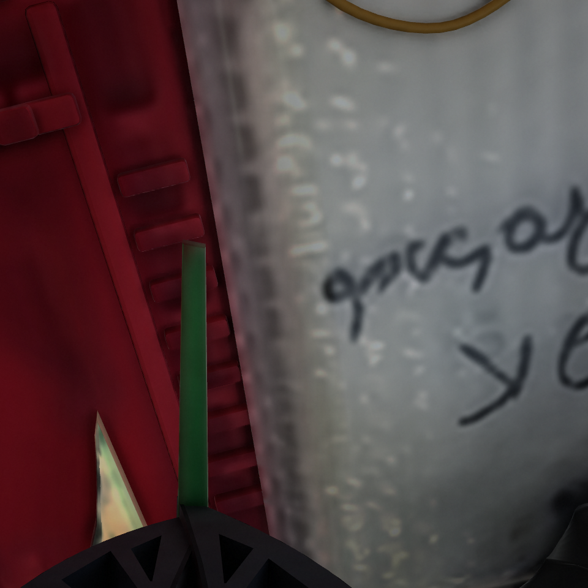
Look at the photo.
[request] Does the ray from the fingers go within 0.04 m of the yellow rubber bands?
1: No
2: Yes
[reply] 1: No
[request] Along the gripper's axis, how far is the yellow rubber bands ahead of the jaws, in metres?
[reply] 0.013 m.
